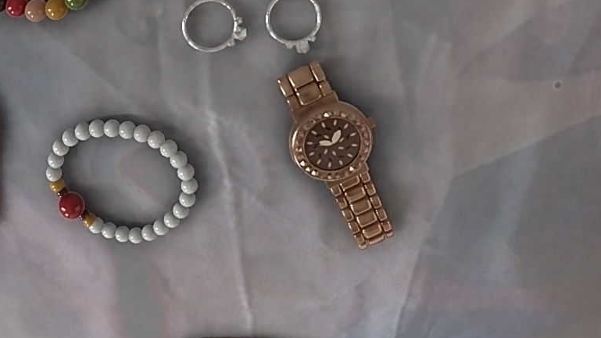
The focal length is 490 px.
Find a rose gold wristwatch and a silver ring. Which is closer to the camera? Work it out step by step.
Rose gold wristwatch: at (339, 148), depth ~ 18.2 cm
Silver ring: at (241, 34), depth ~ 15.7 cm
Compare the depths: 15.7 < 18.2
Answer: silver ring
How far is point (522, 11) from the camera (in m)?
0.176
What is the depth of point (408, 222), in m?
0.221
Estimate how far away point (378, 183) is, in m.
0.207
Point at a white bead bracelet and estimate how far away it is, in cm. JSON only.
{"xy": [72, 202], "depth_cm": 17.1}
